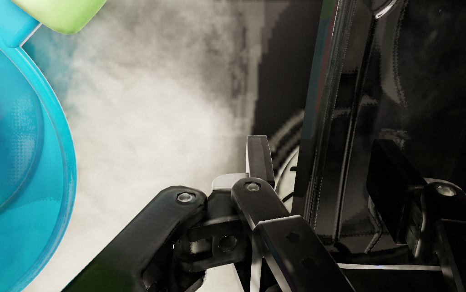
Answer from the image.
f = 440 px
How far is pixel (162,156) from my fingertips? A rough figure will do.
0.06m

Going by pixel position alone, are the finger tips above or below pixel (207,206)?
above

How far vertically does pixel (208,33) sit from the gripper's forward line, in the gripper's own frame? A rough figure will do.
up by 0.04m

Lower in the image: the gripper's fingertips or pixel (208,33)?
the gripper's fingertips

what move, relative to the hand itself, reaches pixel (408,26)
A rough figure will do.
right by 0.04m, up by 0.04m and forward by 0.04m

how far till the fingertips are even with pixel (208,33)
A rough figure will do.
0.02m

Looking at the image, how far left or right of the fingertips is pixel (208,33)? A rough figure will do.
left by 0.04m

